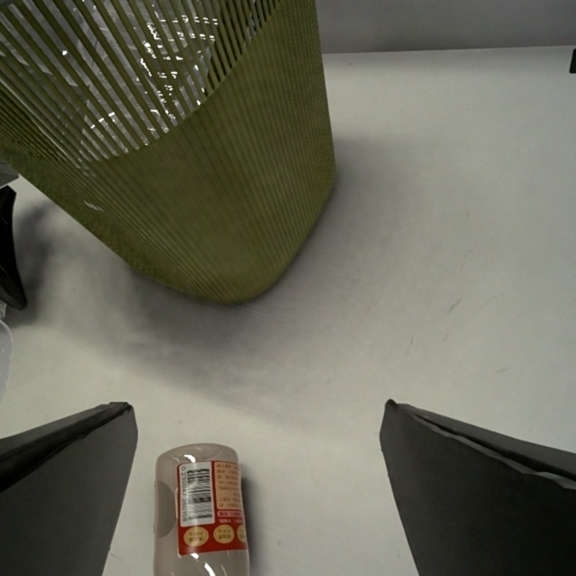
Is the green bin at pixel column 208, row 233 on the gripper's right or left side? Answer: It's left for the green bin at pixel column 208, row 233.
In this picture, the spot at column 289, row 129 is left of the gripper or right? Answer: Pretty sure it's right.
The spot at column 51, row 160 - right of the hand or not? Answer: nope
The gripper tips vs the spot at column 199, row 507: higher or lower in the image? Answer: In the image, the gripper tips appear higher than the spot at column 199, row 507.
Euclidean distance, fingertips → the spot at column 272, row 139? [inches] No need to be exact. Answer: Roughly 10 inches.
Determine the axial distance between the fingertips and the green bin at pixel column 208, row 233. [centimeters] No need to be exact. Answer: Around 21 centimeters to go.
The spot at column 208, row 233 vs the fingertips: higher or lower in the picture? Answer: The spot at column 208, row 233 is higher in the picture.
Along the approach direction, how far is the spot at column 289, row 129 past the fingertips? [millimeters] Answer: Looks like 262 millimeters.
